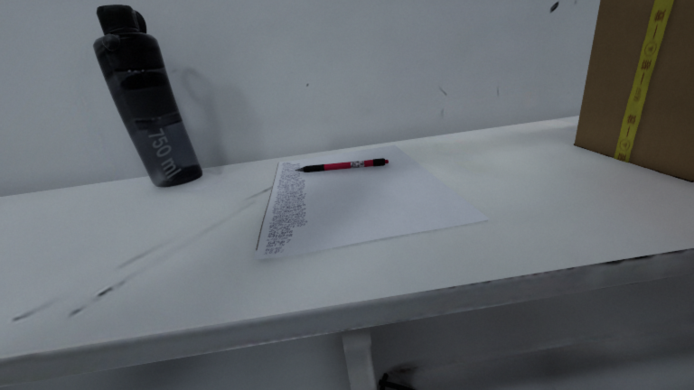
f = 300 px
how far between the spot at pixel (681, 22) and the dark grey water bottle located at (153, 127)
around 623 mm
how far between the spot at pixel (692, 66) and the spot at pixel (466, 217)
around 249 mm
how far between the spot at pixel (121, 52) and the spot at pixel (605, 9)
around 609 mm
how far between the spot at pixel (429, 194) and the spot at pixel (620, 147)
around 241 mm
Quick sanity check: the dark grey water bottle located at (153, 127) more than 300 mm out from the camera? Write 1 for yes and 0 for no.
1
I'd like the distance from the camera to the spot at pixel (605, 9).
around 354 mm
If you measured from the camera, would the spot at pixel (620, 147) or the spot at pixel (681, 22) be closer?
the spot at pixel (681, 22)
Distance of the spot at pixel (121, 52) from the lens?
around 404 mm
